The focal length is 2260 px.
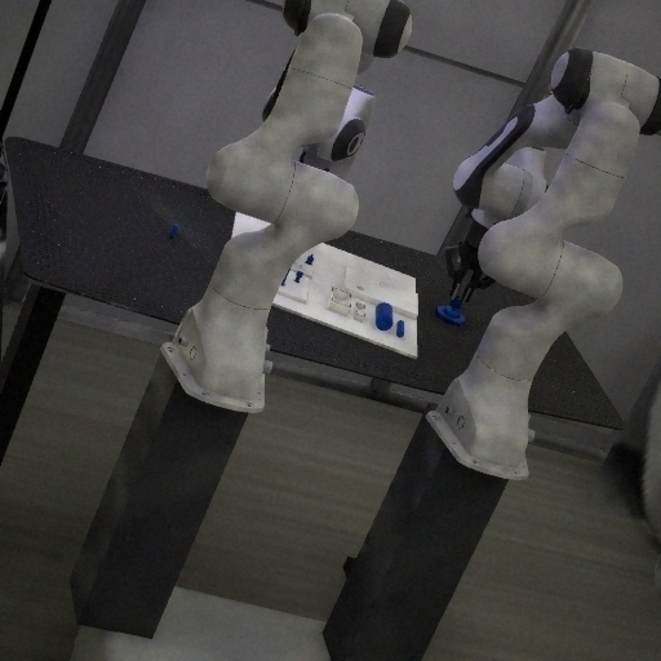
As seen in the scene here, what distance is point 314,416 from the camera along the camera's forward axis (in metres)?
5.61

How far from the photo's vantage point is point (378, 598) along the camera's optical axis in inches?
159.49

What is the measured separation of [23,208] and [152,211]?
0.31 metres

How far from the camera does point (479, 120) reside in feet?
17.73

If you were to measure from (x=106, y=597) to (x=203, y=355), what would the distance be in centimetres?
51.1

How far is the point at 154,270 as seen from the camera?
13.394ft

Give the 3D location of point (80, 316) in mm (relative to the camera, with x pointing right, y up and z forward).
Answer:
(-613, 33, 5539)

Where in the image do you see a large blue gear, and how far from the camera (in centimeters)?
[444, 315], 440.3 centimeters

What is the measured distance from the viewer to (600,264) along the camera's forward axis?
3845 millimetres

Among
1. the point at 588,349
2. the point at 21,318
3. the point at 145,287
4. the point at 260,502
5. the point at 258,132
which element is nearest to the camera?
the point at 258,132

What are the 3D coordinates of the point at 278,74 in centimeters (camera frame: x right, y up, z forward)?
(-12.1, 59.5, 524.7)

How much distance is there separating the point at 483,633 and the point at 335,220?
1573 millimetres

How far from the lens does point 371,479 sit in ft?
17.77

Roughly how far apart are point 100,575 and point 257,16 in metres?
1.70

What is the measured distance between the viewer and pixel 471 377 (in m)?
3.93

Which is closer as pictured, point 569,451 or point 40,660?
point 40,660

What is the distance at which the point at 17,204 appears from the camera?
410.7 cm
